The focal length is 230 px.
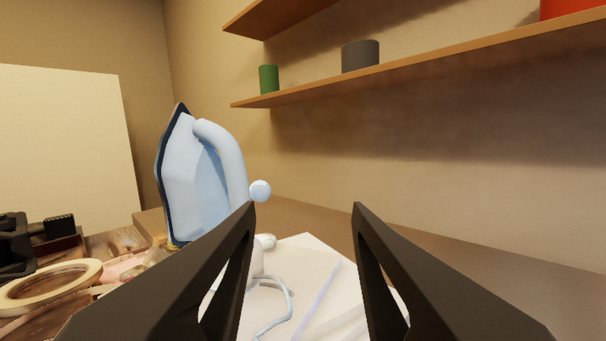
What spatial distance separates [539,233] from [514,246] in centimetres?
7.1

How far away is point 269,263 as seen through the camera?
40.8 centimetres

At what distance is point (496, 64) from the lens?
64.8 centimetres

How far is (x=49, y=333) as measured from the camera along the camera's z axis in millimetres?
461

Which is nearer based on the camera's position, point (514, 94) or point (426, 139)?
point (514, 94)

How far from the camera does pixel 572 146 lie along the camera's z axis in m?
0.60

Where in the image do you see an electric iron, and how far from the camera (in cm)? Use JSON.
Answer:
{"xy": [191, 174], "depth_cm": 31.6}

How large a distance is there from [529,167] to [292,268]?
0.72 meters

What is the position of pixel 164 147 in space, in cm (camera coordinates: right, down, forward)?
(-19.2, -3.2, 32.1)

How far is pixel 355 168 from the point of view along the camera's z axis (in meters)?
1.06

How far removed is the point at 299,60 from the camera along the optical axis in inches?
47.07

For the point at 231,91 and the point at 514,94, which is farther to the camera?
the point at 231,91

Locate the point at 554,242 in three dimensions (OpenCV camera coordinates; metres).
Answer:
(0.682, 0.195, 0.656)

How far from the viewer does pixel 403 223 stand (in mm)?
946

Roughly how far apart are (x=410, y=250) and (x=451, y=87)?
870 mm

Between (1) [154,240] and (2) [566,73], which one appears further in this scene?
(1) [154,240]

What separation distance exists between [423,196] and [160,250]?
0.94 meters

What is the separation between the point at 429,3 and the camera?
768 mm
